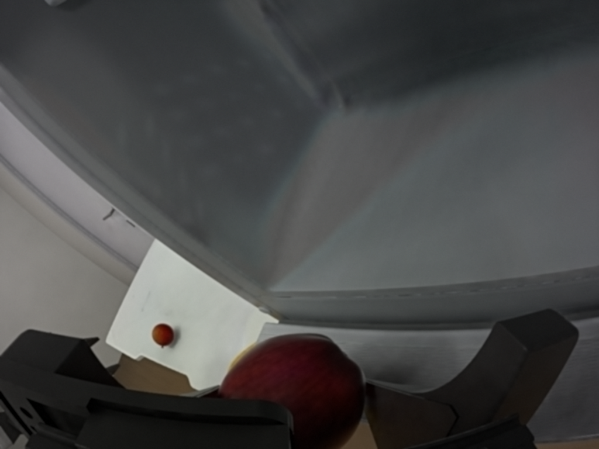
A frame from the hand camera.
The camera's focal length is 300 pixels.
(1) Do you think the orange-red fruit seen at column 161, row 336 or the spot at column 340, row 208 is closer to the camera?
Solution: the spot at column 340, row 208
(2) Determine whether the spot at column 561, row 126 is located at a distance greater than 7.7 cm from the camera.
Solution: yes
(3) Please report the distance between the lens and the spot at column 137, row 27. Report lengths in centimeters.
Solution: 15.3 cm
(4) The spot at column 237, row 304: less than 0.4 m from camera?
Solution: no
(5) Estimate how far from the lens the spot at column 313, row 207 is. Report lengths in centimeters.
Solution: 24.4 cm
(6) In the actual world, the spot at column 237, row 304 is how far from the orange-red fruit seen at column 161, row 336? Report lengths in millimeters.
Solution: 264 mm
